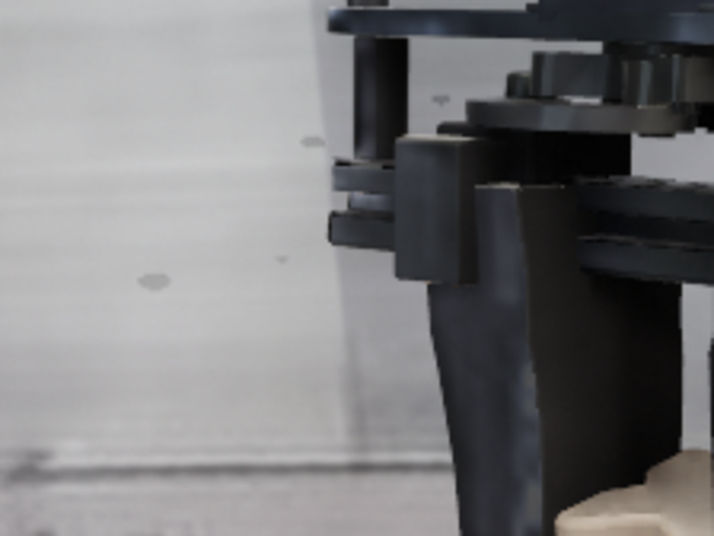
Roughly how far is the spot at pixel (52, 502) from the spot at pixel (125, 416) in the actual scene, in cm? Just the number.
2.0

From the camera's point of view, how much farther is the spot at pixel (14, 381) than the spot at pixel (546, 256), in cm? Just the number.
13.7

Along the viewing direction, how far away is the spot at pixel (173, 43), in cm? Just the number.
34.7

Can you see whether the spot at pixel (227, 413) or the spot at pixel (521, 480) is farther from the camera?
spot at pixel (227, 413)

